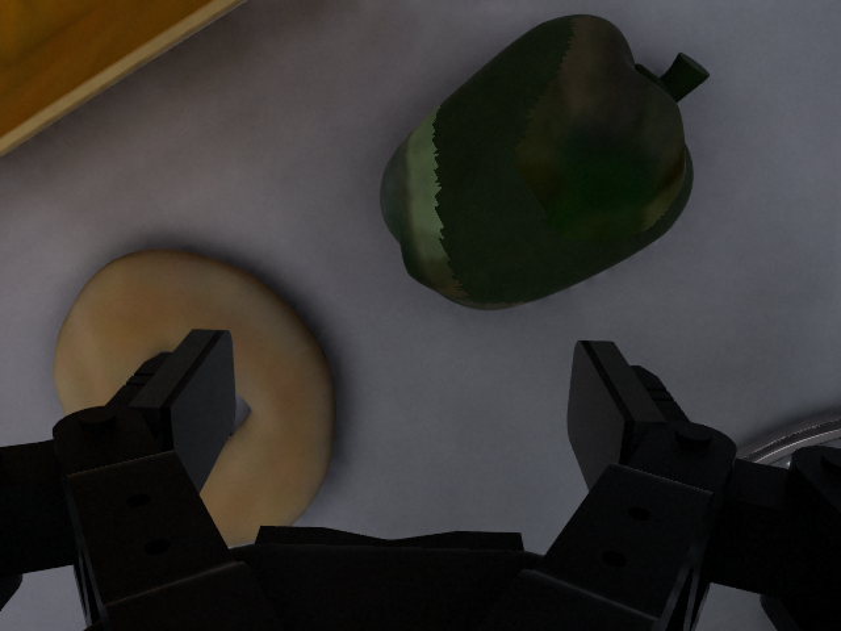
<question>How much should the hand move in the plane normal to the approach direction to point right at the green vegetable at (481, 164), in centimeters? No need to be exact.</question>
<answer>right: 2cm, then up: 4cm</answer>
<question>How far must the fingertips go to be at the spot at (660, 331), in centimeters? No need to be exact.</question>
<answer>12cm</answer>
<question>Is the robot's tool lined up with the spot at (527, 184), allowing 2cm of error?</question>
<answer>no</answer>
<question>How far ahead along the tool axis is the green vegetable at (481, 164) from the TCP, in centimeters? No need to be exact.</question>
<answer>4cm</answer>
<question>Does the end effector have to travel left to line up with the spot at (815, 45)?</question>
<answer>no</answer>
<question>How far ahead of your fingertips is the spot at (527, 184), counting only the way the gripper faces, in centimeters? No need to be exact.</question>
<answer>4cm</answer>
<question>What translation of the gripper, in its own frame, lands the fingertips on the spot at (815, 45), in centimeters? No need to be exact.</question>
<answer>right: 12cm, then up: 6cm, then forward: 8cm</answer>
